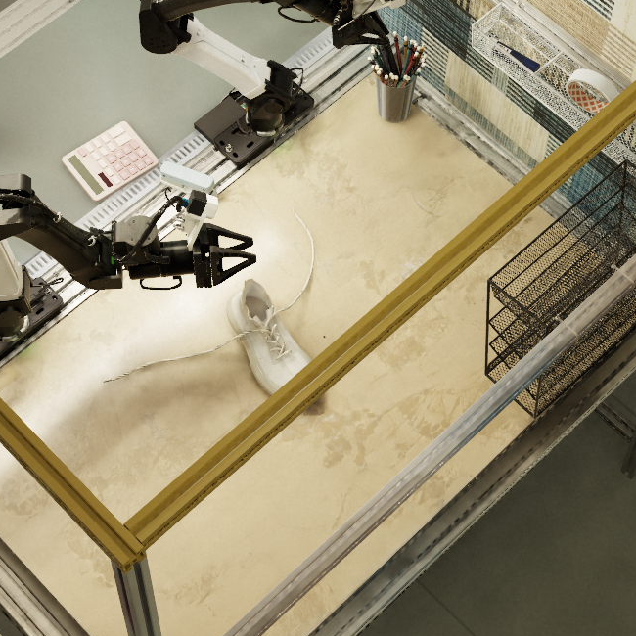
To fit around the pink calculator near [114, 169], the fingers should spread 0.14 m.
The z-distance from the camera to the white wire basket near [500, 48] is 3.04 m.
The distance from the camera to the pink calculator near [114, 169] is 3.36 m.
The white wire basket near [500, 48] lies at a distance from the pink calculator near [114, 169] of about 0.77 m.
